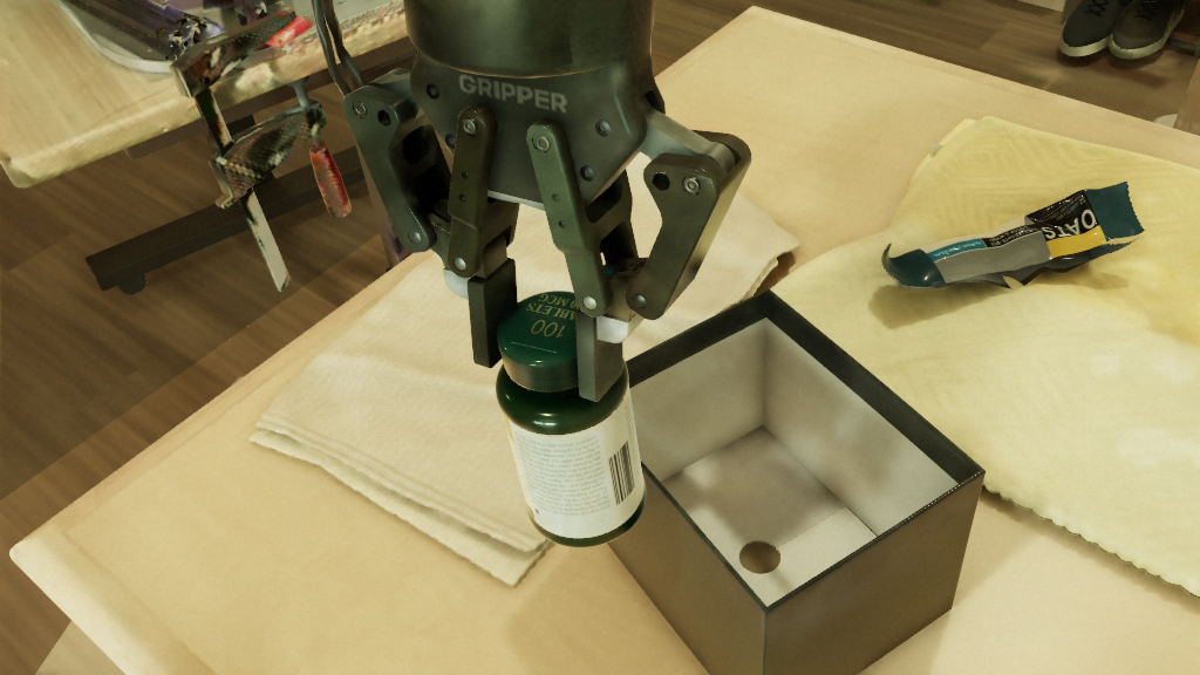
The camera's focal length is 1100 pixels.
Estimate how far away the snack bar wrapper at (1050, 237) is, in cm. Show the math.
Real span ≈ 15.5 cm
Opposite edges: (896, 281), (1135, 214)
Span in pixels = √((1135 - 896)² + (281 - 214)²) = 248 px
Depth = focal length × real span / span in pixels = 1100 × 15.5 / 248 = 68.8 cm
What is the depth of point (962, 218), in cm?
74.7
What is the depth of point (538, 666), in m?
0.547
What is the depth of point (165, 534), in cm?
62.6
